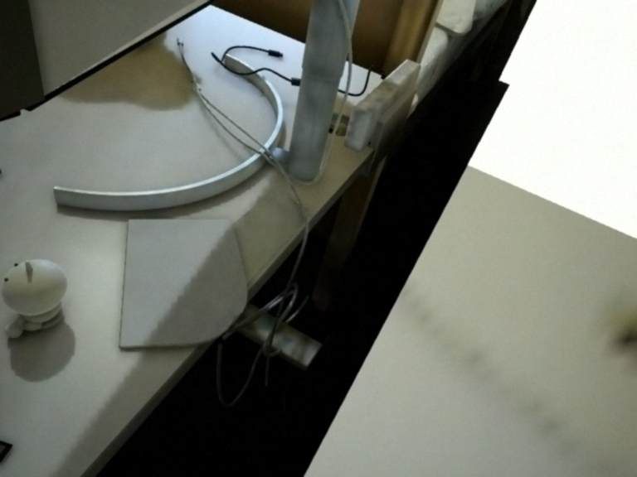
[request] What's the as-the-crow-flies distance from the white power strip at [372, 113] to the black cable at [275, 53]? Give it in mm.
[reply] Approximately 307 mm
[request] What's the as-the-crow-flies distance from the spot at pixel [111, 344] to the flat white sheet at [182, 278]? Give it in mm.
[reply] Approximately 91 mm
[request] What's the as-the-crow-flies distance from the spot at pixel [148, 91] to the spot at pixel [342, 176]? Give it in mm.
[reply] Approximately 319 mm
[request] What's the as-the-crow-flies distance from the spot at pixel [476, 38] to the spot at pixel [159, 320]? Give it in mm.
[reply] Approximately 2239 mm
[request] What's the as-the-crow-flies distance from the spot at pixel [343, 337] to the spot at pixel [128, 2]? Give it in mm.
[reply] Approximately 1081 mm
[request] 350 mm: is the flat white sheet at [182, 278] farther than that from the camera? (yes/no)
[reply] Yes
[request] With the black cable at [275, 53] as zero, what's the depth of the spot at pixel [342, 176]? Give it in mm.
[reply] Approximately -217 mm
